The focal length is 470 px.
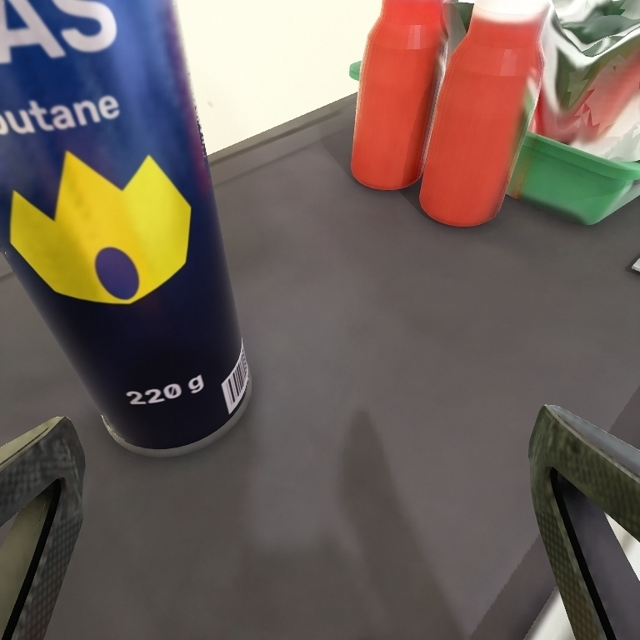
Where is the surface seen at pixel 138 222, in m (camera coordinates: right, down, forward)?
(-0.047, -0.025, 0.122)

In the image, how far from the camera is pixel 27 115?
9.6 cm

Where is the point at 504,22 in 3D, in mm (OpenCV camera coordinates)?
(90, -145, 228)

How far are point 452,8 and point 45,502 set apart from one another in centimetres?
30.2

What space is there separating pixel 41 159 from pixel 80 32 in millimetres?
28

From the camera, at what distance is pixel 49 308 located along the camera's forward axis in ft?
0.455

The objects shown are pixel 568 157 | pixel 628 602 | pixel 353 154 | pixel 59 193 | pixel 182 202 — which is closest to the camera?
pixel 628 602

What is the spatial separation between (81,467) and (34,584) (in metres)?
0.024

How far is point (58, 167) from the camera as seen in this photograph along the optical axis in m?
0.105

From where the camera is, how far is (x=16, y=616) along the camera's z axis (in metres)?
0.079

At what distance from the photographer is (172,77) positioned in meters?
0.113

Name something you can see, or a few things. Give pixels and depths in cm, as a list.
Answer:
- red squeeze bottle (460,159): 27.5 cm

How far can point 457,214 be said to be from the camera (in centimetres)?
30.0

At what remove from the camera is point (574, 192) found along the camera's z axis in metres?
0.296

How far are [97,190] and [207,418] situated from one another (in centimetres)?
10.5

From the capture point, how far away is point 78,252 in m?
0.121

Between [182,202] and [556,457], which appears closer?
[556,457]

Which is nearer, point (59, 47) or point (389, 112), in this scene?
point (59, 47)
